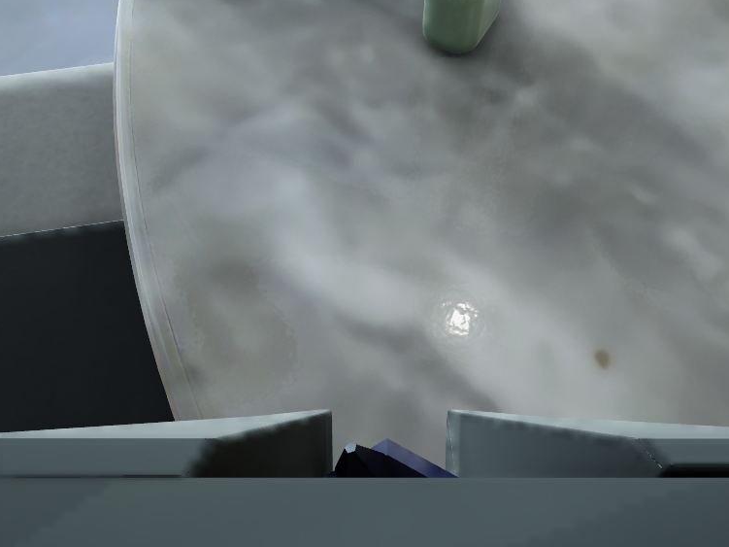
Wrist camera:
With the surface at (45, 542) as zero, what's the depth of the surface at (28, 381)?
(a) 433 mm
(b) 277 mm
b
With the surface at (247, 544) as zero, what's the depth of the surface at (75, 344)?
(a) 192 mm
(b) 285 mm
b
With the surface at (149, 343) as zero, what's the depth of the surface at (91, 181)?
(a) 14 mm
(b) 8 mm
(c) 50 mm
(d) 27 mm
c
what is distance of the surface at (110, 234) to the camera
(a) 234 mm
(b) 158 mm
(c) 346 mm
c
